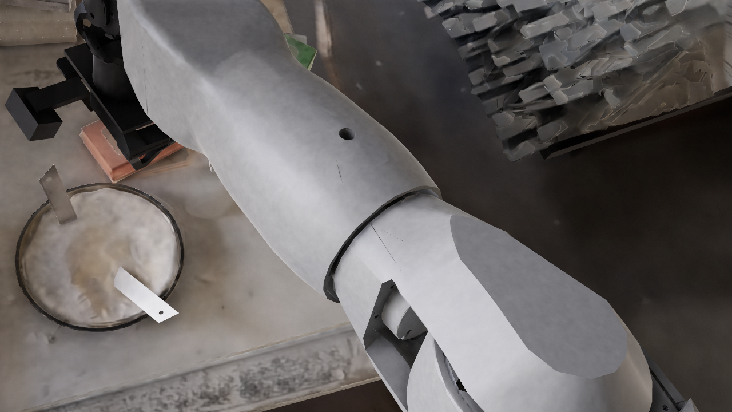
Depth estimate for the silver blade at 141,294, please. 67.6 cm
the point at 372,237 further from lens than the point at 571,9 no
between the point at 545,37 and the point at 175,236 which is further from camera the point at 545,37
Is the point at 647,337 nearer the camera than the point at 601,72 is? no
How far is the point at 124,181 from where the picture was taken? 76.1 cm
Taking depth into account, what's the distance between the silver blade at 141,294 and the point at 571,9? 134.9 cm
